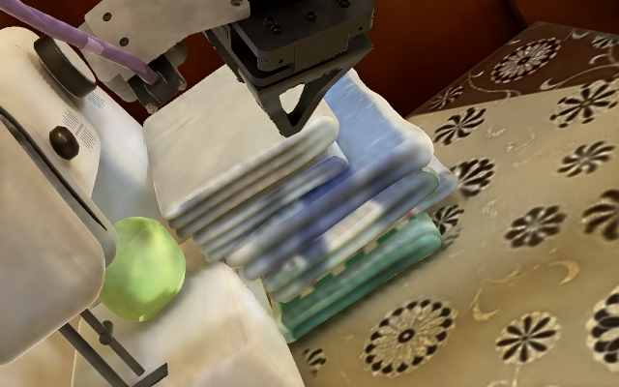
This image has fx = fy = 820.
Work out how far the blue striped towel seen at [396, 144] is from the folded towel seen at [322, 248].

9.2 centimeters.

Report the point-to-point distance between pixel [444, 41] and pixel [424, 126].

12.5 centimeters.

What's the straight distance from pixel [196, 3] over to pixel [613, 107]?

36.7 centimeters.

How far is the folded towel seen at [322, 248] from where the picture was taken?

59.7 centimeters.

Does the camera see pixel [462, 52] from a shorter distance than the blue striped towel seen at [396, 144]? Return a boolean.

False

